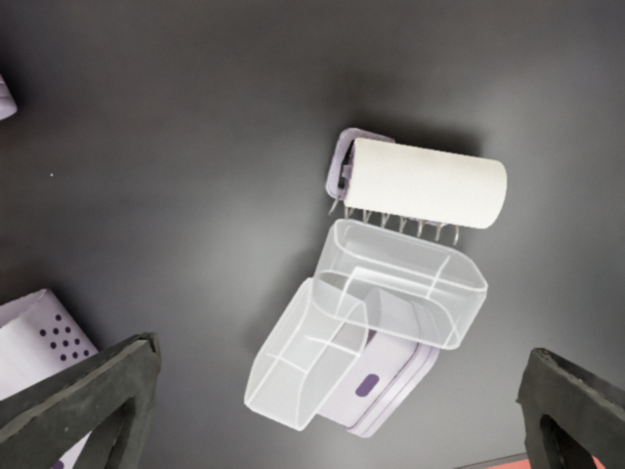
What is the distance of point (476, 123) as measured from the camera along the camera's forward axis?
7.33 inches

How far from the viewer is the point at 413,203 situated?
0.168 m

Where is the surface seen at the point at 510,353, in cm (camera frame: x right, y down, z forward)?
(11.4, 6.8, 23.8)

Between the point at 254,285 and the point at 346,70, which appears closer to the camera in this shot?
the point at 346,70

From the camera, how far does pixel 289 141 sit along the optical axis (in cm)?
19.4

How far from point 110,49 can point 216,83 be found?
0.156ft

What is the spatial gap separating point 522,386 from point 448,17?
0.478 ft

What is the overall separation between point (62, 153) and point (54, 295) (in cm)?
8.1

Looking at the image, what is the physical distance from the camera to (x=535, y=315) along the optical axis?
0.226 meters

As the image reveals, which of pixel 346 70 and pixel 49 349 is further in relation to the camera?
pixel 49 349

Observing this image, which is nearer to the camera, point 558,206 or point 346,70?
point 346,70

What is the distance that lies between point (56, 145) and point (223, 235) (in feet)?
0.297

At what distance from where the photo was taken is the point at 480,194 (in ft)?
0.542

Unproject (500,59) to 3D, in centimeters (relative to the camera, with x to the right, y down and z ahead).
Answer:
(8.0, -7.4, 17.5)

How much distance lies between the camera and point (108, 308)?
0.239 metres

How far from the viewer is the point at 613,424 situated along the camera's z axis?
0.062 m

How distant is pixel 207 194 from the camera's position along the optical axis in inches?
8.14
